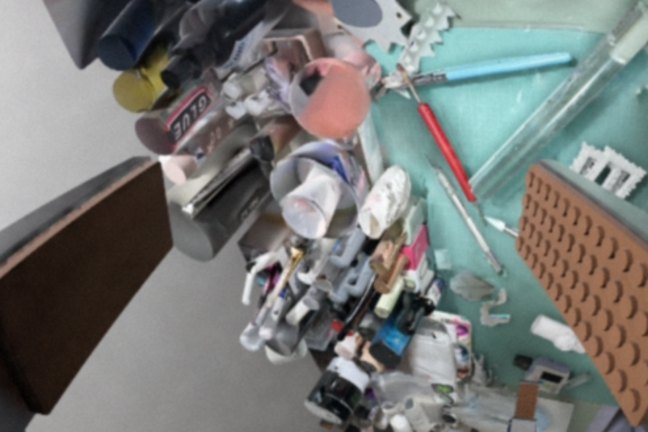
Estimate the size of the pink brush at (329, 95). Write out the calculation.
Real size ≈ 4.9 cm
Edge pixels: (288, 95), (369, 95)
Size in the image = 369 − 288 = 81 px
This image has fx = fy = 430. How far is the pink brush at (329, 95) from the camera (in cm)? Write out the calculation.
Distance from the camera = focal length × real size ÷ size in the image = 430 × 4.9 ÷ 81 = 26.0 cm
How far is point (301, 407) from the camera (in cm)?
74.6
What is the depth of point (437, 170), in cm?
34.5
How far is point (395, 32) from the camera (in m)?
0.273
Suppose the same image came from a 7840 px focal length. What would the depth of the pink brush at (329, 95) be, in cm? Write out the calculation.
Distance from the camera = focal length × real size ÷ size in the image = 7840 × 4.9 ÷ 81 = 474.3 cm
